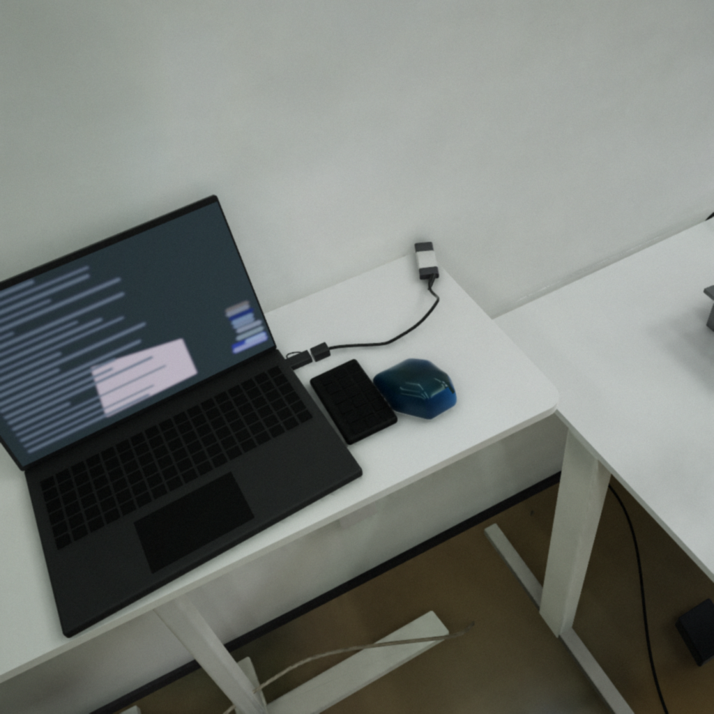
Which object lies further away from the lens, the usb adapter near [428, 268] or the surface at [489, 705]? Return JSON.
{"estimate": "surface at [489, 705]"}

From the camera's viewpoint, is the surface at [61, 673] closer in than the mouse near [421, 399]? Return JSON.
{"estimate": false}

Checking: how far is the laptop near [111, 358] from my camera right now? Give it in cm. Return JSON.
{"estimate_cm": 81.9}

